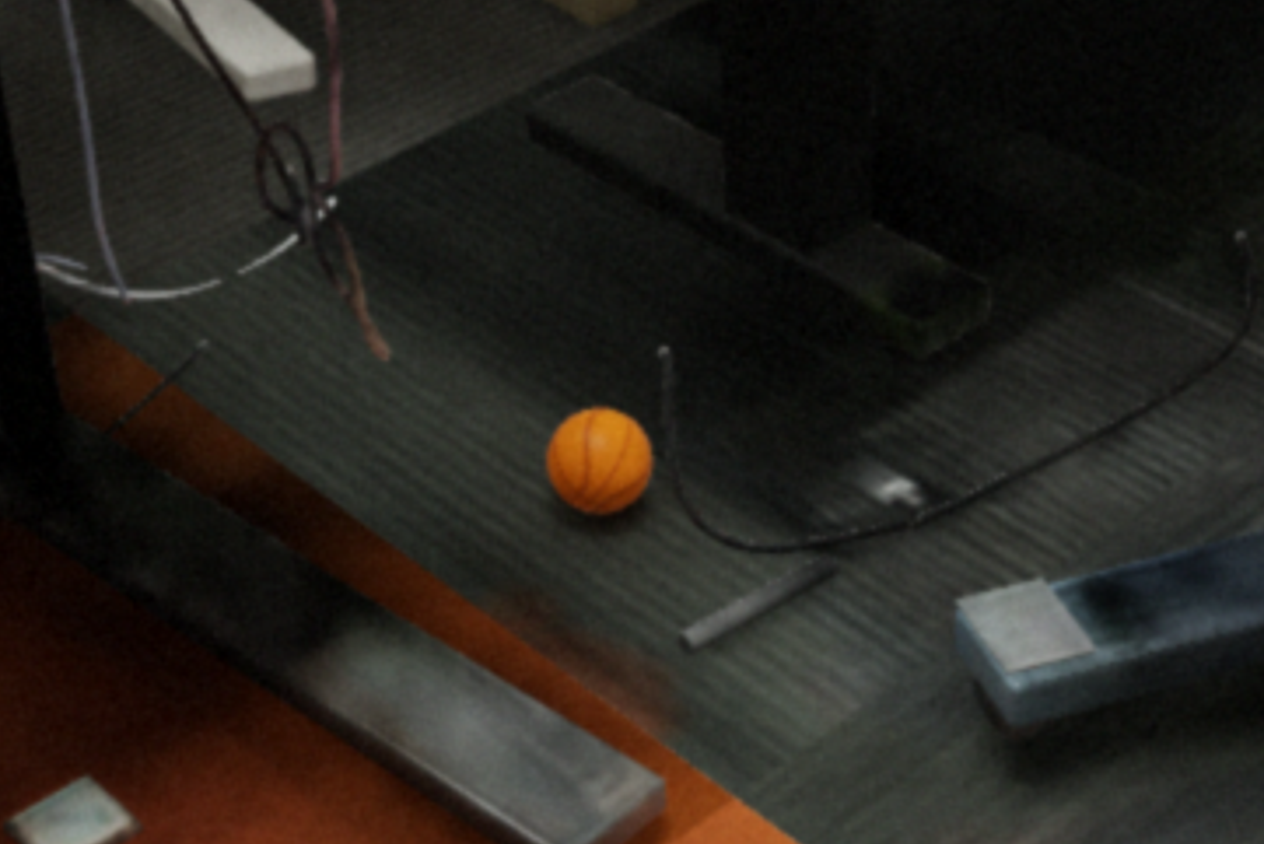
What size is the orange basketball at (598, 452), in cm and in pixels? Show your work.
Real size ≈ 6.1 cm
Opposite edges: (598, 410), (598, 514)
Apparent size = 514 - 410 = 104 px
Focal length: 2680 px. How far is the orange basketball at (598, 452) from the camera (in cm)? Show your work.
Depth = focal length · real size / apparent size = 2680 · 6.1 / 104 = 157.2 cm
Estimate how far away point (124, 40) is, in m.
2.101
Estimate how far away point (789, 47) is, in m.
1.663
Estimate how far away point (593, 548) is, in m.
1.562
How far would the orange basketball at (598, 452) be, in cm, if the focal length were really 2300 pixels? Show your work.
Depth = focal length · real size / apparent size = 2300 · 6.1 / 104 = 134.9 cm
